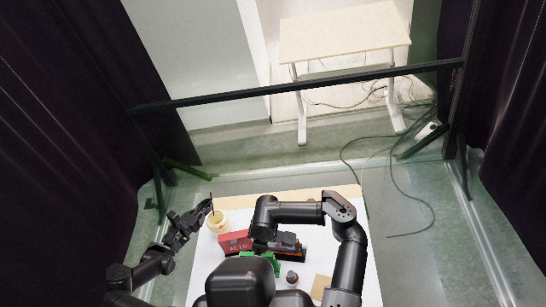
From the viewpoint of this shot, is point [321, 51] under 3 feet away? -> Nope.
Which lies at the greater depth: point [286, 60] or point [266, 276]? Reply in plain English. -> Point [286, 60] sits farther back.
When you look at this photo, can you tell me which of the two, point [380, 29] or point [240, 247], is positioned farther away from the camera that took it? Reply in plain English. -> It would be point [380, 29].
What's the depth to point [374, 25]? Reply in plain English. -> Point [374, 25] sits about 8.1 feet away.
